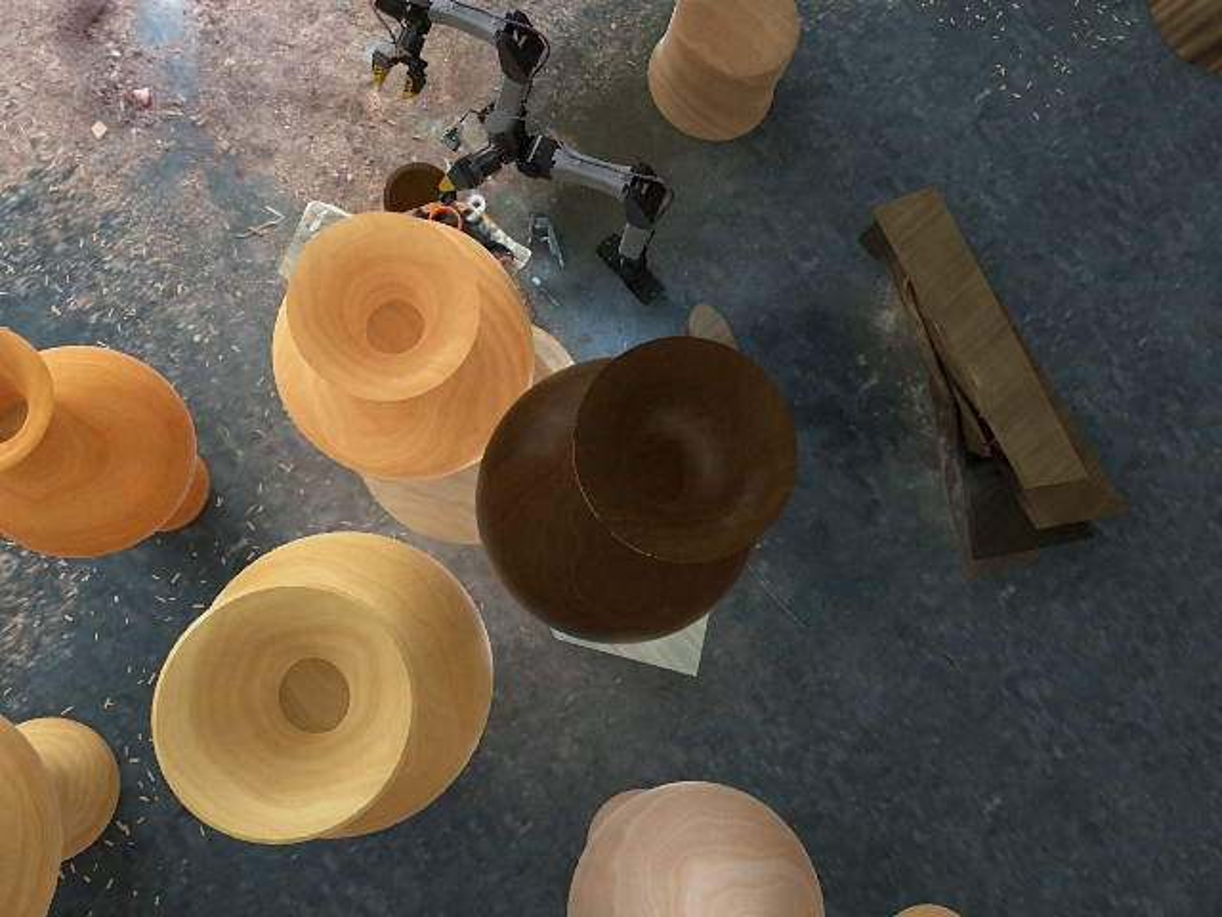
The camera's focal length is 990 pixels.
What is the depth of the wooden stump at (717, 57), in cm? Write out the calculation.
Real size ≈ 30.3 cm
Edge pixels: (666, 34), (776, 83)
Size in pixels = √((776 - 666)² + (83 - 34)²) = 120 px
Depth = focal length · real size / size in pixels = 990 · 30.3 / 120 = 250.0 cm
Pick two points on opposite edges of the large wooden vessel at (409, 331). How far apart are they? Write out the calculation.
Real size ≈ 47.8 cm
Edge pixels: (365, 473), (444, 223)
Size in pixels = √((444 - 365)² + (473 - 223)²) = 262 px
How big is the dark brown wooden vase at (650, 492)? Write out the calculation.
Real size ≈ 49.4 cm
Edge pixels: (511, 406), (752, 556)
Size in pixels = √((752 - 511)² + (556 - 406)²) = 284 px
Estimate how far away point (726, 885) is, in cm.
155.5
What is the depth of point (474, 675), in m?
1.61
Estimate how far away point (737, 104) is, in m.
2.50
